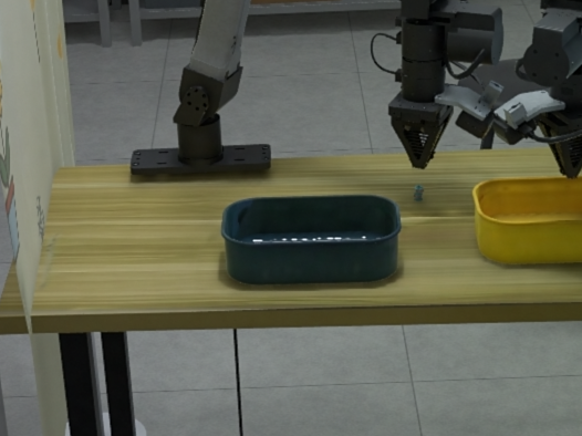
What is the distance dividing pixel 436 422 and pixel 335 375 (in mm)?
260

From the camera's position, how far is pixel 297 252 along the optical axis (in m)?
1.842

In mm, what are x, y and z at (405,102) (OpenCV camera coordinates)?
(148, -150, 1986)

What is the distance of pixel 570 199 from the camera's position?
78.40 inches

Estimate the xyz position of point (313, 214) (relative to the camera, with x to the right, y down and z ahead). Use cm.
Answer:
(2.9, -0.5, 196.0)

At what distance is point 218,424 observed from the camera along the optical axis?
2938 millimetres

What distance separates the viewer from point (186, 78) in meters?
2.093

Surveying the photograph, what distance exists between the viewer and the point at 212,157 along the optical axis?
84.64 inches

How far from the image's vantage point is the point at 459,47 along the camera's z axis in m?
1.927

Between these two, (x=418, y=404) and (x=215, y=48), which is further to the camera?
(x=418, y=404)

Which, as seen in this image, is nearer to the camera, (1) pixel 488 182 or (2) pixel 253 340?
(1) pixel 488 182

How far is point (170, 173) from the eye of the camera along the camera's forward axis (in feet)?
7.058

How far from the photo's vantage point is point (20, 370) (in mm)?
3146

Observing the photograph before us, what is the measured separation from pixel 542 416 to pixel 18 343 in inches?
43.91

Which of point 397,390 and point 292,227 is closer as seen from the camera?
point 292,227

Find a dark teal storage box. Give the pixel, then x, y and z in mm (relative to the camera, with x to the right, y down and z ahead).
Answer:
[367,230], at (99, 16, 1968)

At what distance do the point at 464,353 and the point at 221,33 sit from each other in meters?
1.292

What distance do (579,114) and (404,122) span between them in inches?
10.05
